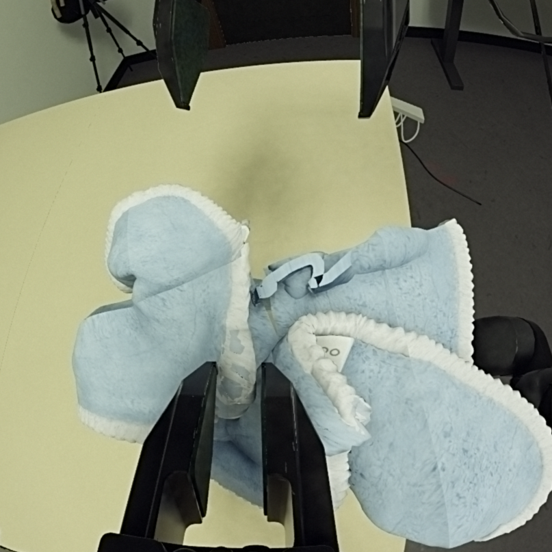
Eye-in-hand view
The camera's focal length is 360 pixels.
the spot at (510, 172) distance from viewpoint ... 130.4 centimeters
relative depth the spot at (465, 92) wrt the spot at (84, 395) ... 138.5 centimeters
which farther the spot at (40, 433) vs the spot at (306, 346) ... the spot at (40, 433)
the spot at (402, 462) observed depth ... 12.7 centimeters
